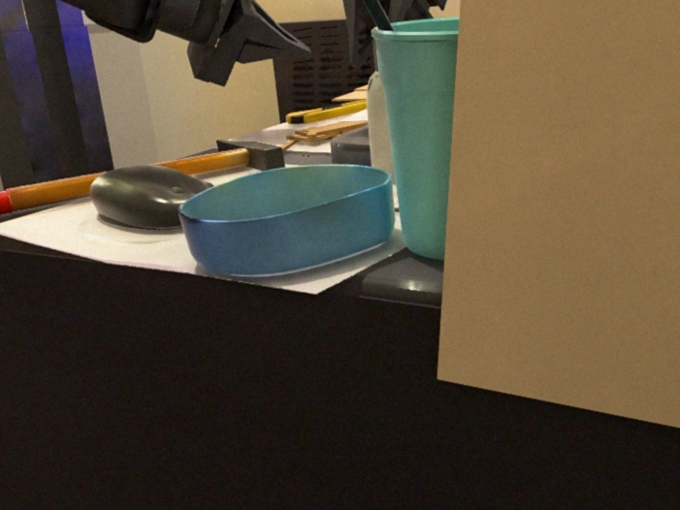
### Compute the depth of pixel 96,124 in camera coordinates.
About 44.7in from the camera.

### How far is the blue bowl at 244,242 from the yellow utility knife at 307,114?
They're about 18.0in apart.

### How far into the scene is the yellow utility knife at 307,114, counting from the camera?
The depth is 30.7in.

